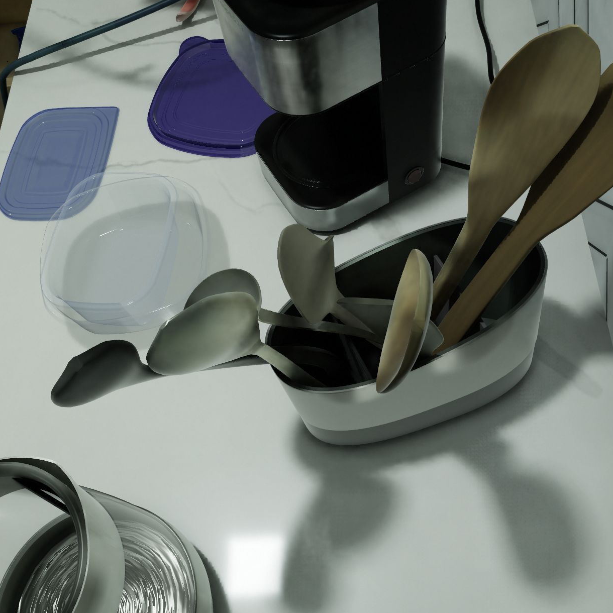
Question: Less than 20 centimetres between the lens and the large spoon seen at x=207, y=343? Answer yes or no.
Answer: No

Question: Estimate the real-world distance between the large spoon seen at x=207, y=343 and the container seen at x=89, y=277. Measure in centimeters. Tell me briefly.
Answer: I'd say 39.4 centimetres.

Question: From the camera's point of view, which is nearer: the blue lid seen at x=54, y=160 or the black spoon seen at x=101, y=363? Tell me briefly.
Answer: The black spoon is nearer.

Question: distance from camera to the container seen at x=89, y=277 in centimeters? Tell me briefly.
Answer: The depth is 75.3 centimetres.

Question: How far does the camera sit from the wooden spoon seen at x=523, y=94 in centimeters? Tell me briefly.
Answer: I'd estimate 46.2 centimetres.

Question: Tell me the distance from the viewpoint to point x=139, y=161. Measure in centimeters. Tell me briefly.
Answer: Somewhere near 83.4 centimetres.

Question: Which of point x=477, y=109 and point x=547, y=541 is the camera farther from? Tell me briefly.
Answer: Point x=477, y=109 sits farther back.

